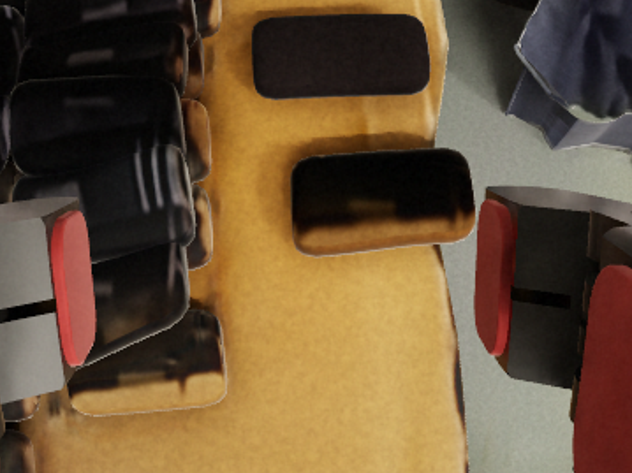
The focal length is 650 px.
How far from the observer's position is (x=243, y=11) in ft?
0.994

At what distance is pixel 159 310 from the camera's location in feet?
0.757

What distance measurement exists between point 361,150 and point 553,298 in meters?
0.164

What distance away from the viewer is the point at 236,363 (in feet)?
0.867

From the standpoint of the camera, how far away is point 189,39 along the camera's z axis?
0.867ft

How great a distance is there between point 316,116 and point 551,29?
29.7 cm

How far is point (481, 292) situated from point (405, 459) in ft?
0.421

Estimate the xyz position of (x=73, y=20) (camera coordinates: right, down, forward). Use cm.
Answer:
(-10.0, -9.4, 25.3)

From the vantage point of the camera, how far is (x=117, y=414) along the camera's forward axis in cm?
24.9

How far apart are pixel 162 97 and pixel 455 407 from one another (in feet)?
0.565

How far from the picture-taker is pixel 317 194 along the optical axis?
26.3cm

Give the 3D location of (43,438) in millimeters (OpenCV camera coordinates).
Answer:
(-119, 85, 255)

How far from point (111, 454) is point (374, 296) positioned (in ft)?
0.426

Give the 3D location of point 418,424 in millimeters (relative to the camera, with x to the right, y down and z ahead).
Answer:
(43, 77, 260)

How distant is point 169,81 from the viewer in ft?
0.822

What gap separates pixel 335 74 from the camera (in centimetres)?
27.8

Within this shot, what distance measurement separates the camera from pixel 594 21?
0.442 meters

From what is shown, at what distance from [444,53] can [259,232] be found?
0.125 metres
